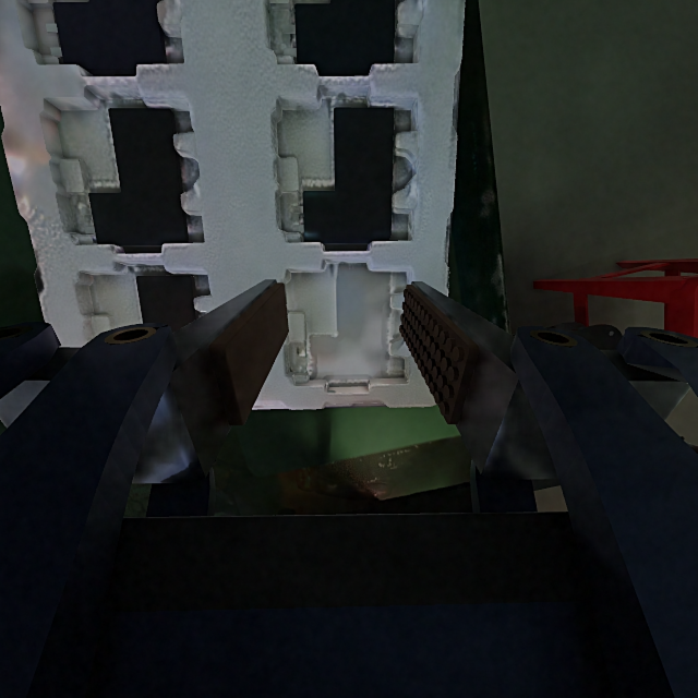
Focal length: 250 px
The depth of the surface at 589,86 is 911 millimeters.
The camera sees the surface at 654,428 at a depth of 22 millimeters.
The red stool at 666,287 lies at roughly 646 millimeters from the camera.
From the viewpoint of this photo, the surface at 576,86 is 910 millimeters away.
